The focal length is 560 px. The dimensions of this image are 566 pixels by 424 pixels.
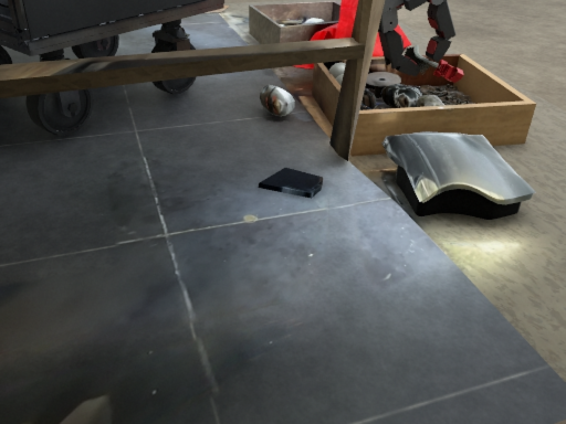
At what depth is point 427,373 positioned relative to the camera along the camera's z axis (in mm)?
706

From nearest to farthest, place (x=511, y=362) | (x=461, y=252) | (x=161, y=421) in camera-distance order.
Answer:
1. (x=161, y=421)
2. (x=511, y=362)
3. (x=461, y=252)

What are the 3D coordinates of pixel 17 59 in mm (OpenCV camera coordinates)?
(-782, -450, 1655)

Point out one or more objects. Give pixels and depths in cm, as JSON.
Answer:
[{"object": "curved silver-grey panel", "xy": [481, 178], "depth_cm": 102.3}, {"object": "black phone", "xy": [297, 182], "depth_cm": 107.9}]

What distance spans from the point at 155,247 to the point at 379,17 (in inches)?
22.12

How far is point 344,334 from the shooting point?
0.760m

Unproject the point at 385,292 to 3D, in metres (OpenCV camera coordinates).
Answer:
(0.151, 0.119, 0.834)

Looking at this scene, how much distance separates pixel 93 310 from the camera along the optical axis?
2.569 feet

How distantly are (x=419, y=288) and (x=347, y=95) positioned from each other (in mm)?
427

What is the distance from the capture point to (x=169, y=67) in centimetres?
89.5

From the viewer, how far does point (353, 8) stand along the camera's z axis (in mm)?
1623

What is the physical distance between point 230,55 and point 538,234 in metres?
0.625

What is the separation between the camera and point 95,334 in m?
0.747

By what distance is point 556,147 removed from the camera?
1.308m

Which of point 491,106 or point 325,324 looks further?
point 491,106

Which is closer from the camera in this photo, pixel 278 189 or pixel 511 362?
pixel 511 362

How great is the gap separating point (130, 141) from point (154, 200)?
0.255 m

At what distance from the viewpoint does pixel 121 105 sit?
54.70 inches
